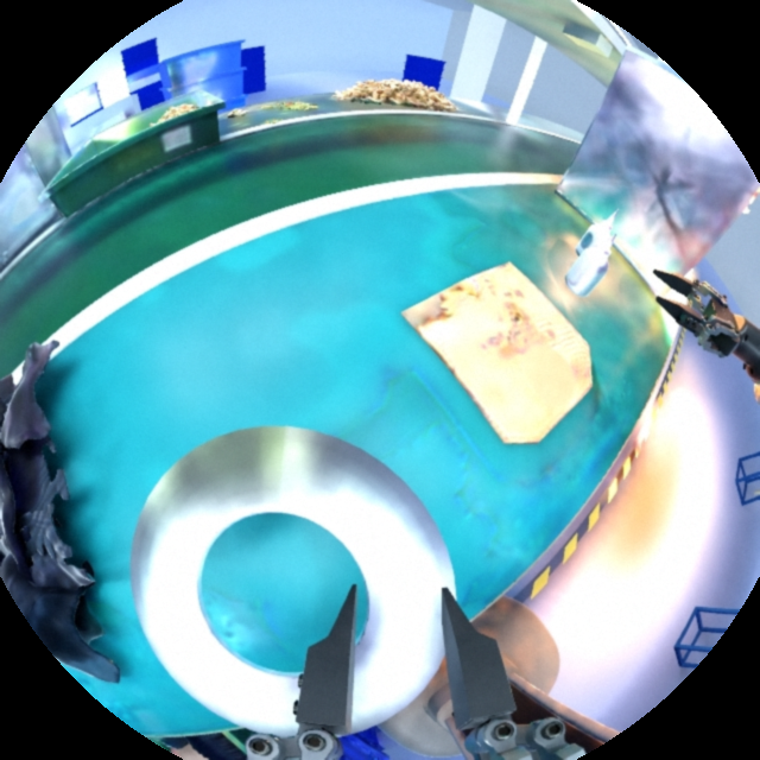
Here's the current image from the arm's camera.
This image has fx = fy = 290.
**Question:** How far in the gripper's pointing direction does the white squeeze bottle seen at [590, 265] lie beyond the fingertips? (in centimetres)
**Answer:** 21.2 centimeters.

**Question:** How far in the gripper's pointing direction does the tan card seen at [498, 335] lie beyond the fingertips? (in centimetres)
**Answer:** 17.9 centimeters.

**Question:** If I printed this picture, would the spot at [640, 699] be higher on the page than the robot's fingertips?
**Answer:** No.

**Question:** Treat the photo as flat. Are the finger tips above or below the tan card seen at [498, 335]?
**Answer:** Below.

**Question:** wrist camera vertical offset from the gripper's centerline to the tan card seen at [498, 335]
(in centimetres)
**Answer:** Up: 8.1 centimeters.

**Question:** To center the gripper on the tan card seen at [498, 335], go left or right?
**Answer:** Right.

